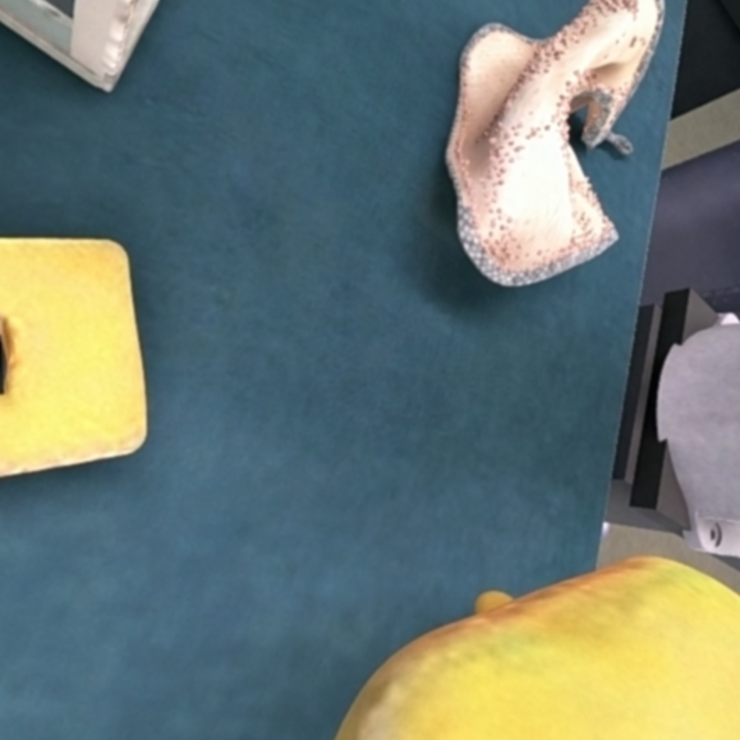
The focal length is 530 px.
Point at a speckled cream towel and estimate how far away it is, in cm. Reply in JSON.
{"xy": [527, 149], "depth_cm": 23.8}
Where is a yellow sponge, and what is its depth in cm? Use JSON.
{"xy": [49, 322], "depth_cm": 16.0}
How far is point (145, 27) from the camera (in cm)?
21.6
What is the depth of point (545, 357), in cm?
32.6
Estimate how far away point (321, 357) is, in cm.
24.5
